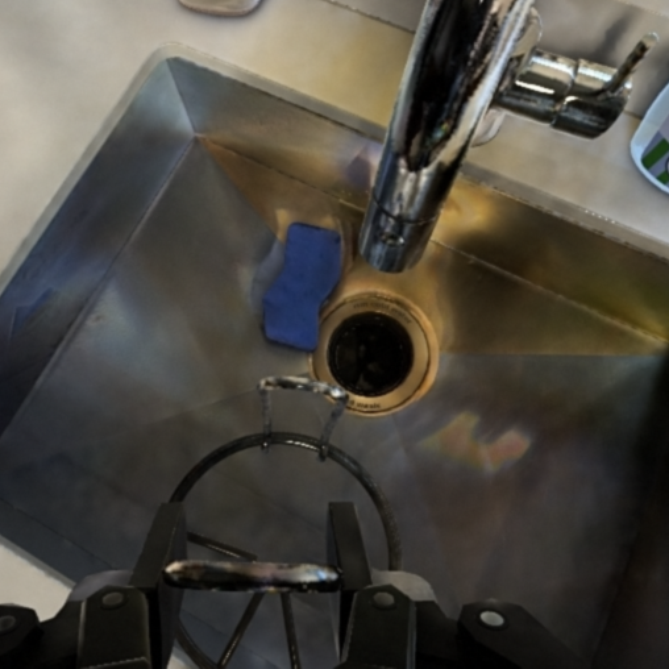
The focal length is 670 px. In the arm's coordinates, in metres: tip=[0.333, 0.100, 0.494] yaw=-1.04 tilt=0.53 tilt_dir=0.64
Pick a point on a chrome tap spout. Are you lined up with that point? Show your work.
Chrome tap spout: at (419, 182)
Where the gripper would land: (307, 522)
Offset right in the picture ≈ 0.050 m
Offset up in the picture ≈ 0.111 m
Picture right, in the arm's axes = (cos(yaw), sin(yaw)) = (cos(-1.04), sin(-1.04)) = (0.506, -0.862)
Picture up, in the arm's axes = (-sin(yaw), cos(yaw)) = (0.862, 0.506)
Move = offset right × picture right + offset up × picture up = 0.050 × (0.506, -0.862) + 0.111 × (0.862, 0.506) = (0.121, 0.013) m
Target = tip + move = (0.333, 0.100) + (0.121, 0.013) = (0.454, 0.113) m
Length of the move = √(0.121² + 0.013²) = 0.122 m
Lined up (within 0.02 m)? 0.122 ≥ 0.02, so no
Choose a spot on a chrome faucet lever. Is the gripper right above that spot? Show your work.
Chrome faucet lever: at (595, 112)
Where the gripper would land: (307, 522)
Offset right in the picture ≈ 0.206 m
Offset up in the picture ≈ 0.266 m
Picture right, in the arm's axes = (cos(yaw), sin(yaw)) = (cos(-1.04), sin(-1.04)) = (0.506, -0.862)
Picture up, in the arm's axes = (-sin(yaw), cos(yaw)) = (0.862, 0.506)
Move = offset right × picture right + offset up × picture up = 0.206 × (0.506, -0.862) + 0.266 × (0.862, 0.506) = (0.334, -0.043) m
Target = tip + move = (0.333, 0.100) + (0.334, -0.043) = (0.667, 0.057) m
Length of the move = √(0.334² + (-0.043)²) = 0.337 m
Lined up (within 0.02 m)? 0.337 ≥ 0.02, so no
